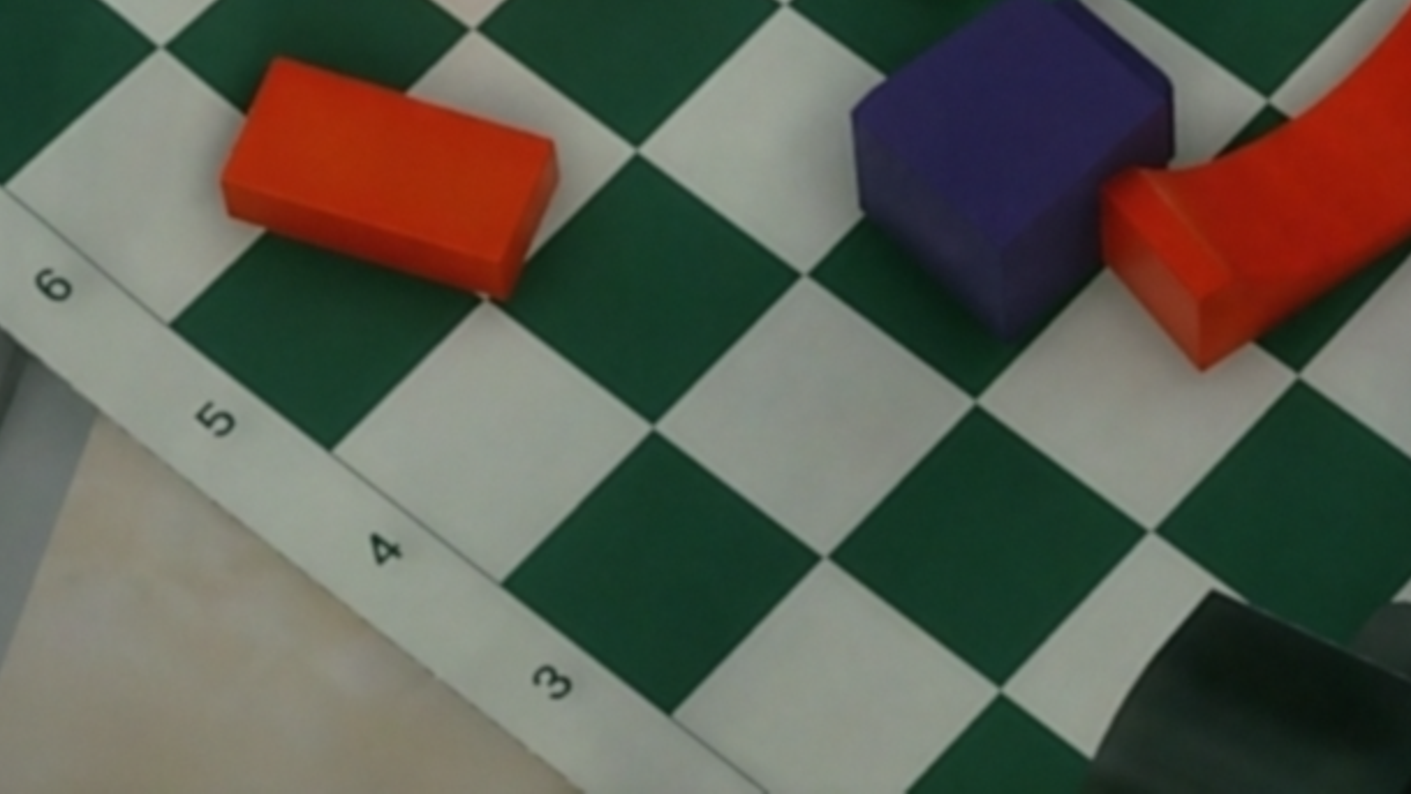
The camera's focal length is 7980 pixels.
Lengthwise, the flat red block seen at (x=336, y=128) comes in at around 0.05 m.
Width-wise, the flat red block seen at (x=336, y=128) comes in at 0.03 m.
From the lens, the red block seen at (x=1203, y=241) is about 1.29 m away.
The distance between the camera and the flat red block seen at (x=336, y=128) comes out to 1.32 m.
